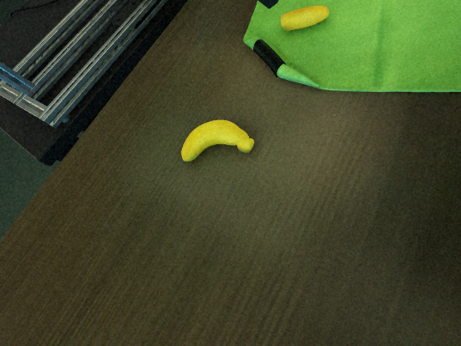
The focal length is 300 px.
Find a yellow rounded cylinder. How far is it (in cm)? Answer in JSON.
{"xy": [313, 16], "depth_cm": 30.4}
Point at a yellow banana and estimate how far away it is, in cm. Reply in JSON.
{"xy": [199, 141], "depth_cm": 26.9}
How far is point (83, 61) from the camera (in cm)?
50.7
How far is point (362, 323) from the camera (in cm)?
18.3
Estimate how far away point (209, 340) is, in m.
0.205
